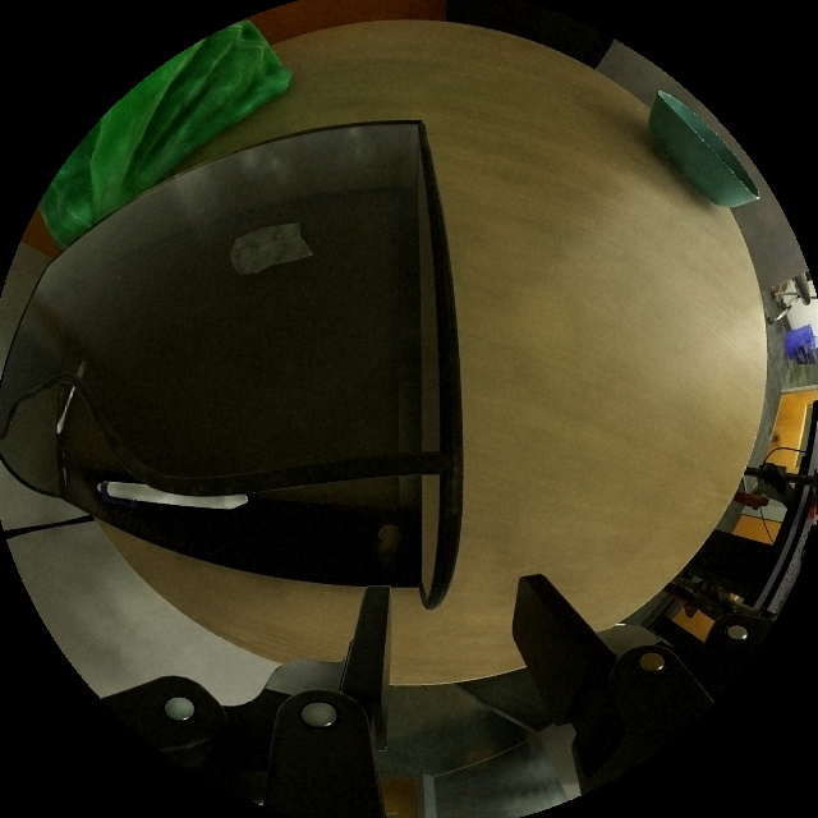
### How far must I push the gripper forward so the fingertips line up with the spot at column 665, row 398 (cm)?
6.3 centimetres.

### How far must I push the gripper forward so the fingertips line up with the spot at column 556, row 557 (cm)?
6.2 centimetres.

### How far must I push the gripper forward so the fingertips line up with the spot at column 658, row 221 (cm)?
6.4 centimetres.

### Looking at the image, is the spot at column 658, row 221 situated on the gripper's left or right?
Right.

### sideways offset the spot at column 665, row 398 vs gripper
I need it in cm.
Right by 14.6 centimetres.

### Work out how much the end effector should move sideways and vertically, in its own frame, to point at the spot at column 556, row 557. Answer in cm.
Right by 6.5 centimetres, down by 1.9 centimetres.

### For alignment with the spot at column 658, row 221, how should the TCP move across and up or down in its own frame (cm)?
Right by 19.4 centimetres, up by 21.4 centimetres.

